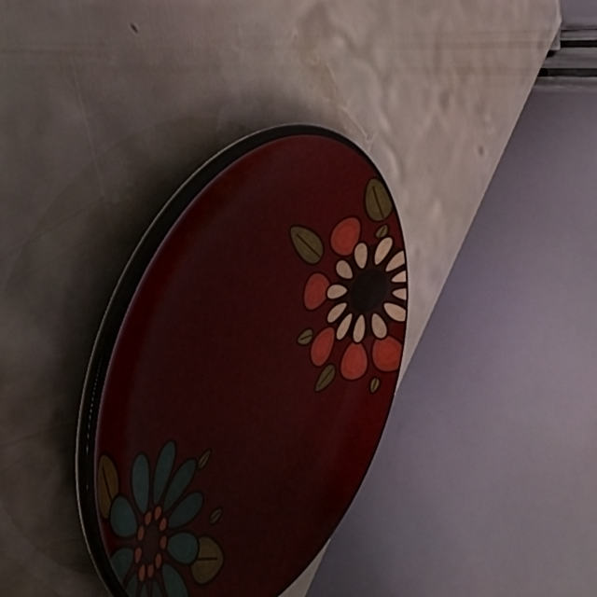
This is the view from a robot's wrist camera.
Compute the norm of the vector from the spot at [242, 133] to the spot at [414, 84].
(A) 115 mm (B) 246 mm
A
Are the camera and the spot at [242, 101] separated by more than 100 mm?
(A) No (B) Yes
B
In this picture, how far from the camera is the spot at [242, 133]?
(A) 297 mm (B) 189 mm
B
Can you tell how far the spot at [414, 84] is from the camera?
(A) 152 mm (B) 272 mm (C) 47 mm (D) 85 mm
B
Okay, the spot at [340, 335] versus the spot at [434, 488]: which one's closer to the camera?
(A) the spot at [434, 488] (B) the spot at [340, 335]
B
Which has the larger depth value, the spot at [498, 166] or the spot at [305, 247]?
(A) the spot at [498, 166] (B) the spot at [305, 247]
A
